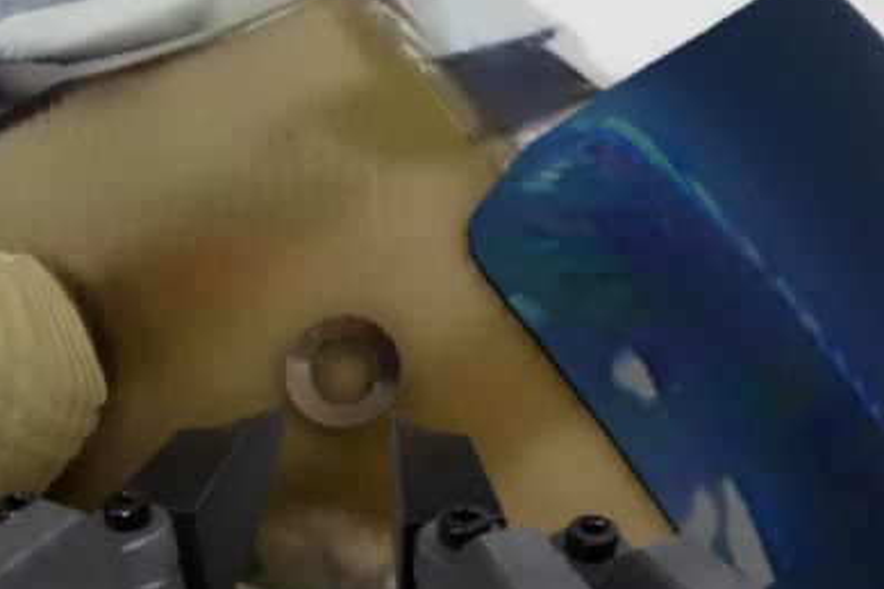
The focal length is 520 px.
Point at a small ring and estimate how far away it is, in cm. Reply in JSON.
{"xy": [296, 360], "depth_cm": 14.2}
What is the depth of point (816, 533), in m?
0.124
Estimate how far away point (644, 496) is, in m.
0.139
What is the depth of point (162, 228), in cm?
16.3
